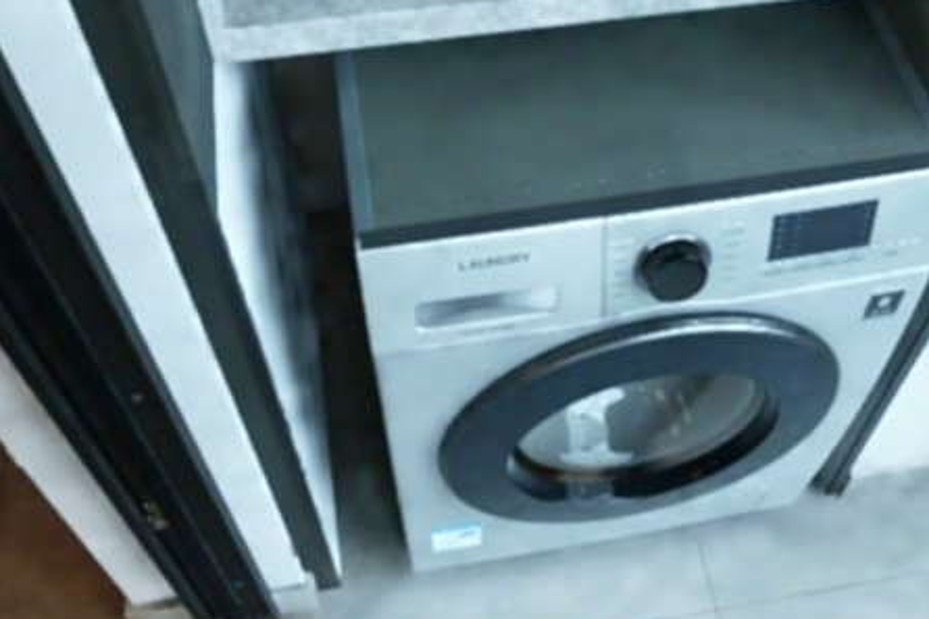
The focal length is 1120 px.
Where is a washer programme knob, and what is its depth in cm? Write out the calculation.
Location: (680, 265)
Opposite edges: (645, 286), (705, 256)
Size in the image = √((705 - 645)² + (286 - 256)²) = 67 px
Physical size ≈ 6.4 cm
Depth = focal length × physical size / size in the image = 1120 × 6.4 / 67 = 107.0 cm
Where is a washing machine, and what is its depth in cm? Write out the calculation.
Location: (625, 417)
Opposite edges: (439, 474), (837, 360)
Size in the image = √((837 - 439)² + (474 - 360)²) = 414 px
Physical size ≈ 47.1 cm
Depth = focal length × physical size / size in the image = 1120 × 47.1 / 414 = 127.4 cm
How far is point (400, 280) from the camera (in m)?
1.044
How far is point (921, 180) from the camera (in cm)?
109.6
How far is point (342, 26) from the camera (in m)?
1.045
